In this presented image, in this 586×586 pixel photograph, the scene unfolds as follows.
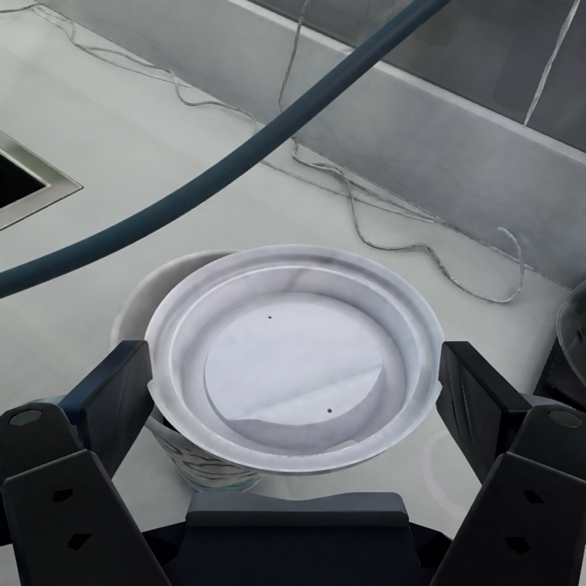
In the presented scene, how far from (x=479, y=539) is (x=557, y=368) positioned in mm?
286

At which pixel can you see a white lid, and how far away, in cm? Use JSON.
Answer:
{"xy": [318, 378], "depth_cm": 14.1}

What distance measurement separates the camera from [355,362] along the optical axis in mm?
147

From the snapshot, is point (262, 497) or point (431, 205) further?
point (431, 205)

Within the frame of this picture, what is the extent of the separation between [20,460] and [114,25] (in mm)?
585

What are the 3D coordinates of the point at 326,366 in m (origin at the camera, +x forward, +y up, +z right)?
(0.145, -0.025, 0.011)

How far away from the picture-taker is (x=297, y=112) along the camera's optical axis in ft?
0.497

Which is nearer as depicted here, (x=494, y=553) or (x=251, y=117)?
(x=494, y=553)

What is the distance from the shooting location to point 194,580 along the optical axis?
0.050 metres

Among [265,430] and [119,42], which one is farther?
[119,42]

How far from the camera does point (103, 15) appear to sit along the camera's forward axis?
50.9 cm

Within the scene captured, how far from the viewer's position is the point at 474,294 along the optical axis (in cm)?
35.3

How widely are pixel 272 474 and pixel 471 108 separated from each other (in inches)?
13.25

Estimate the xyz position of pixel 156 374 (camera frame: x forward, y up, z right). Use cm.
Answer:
(13.1, -2.5, -4.2)

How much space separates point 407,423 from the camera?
0.392 ft

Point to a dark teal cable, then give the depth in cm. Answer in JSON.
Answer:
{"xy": [406, 20], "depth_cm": 15.2}

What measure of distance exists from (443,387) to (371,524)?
68 mm

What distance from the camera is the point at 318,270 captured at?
16.9 cm

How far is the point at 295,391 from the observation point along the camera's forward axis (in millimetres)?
137
